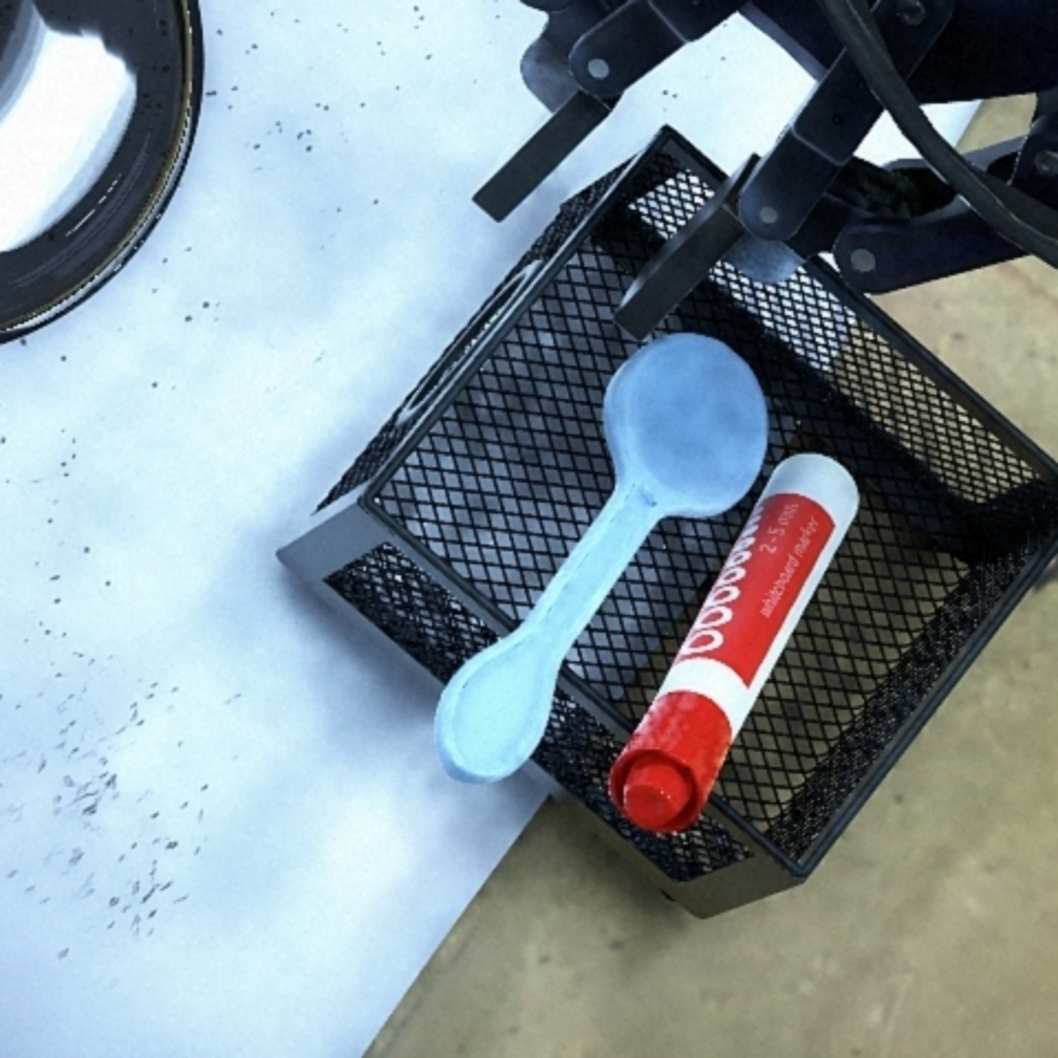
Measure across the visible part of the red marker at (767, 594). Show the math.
Actual size: about 1.7 cm
Opposite edges: (723, 570), (801, 612)
Size in the image = sqrt((801 - 723)^2 + (612 - 570)^2) = 89 px
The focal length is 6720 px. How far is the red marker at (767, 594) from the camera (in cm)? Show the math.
Depth = focal length * actual size / size in the image = 6720 * 1.7 / 89 = 128.4 cm
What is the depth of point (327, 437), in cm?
130.9
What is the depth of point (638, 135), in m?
1.339
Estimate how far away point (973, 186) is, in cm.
114.1
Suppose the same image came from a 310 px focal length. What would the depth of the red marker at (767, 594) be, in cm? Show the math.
Depth = focal length * actual size / size in the image = 310 * 1.7 / 89 = 5.9 cm
